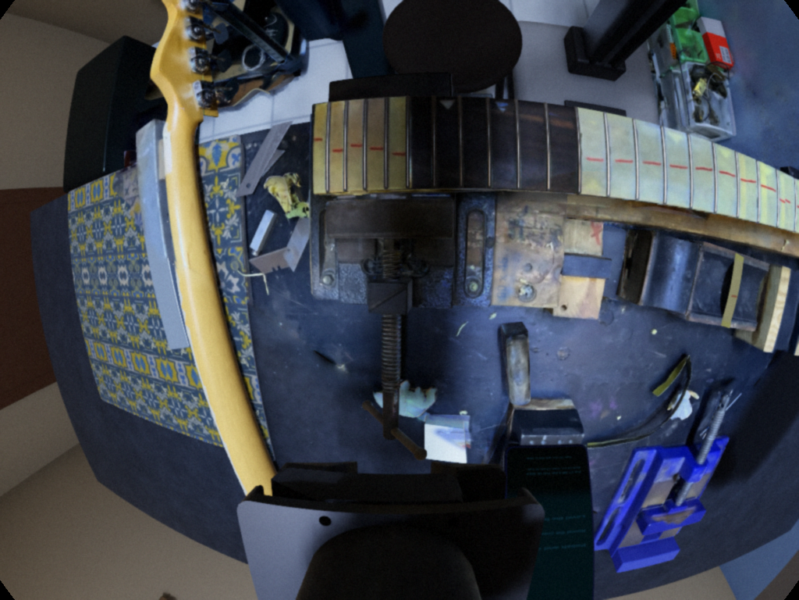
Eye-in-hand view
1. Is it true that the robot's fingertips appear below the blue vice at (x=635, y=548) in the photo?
no
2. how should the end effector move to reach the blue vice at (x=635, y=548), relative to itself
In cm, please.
right 31.6 cm / down 21.7 cm / forward 10.8 cm
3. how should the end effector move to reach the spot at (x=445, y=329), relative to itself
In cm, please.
right 4.4 cm / up 8.7 cm / forward 10.2 cm
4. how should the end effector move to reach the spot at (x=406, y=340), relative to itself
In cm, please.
right 1.0 cm / up 7.7 cm / forward 11.1 cm
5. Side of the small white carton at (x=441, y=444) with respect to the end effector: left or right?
right
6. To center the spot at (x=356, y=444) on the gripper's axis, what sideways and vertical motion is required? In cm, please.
left 4.4 cm / down 4.0 cm
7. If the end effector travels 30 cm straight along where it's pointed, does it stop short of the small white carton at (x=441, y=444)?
no
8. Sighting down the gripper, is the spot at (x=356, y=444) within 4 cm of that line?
no
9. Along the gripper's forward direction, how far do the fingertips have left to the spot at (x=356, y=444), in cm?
roughly 15.6 cm
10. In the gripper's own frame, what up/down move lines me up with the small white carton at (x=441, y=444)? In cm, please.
down 2.5 cm
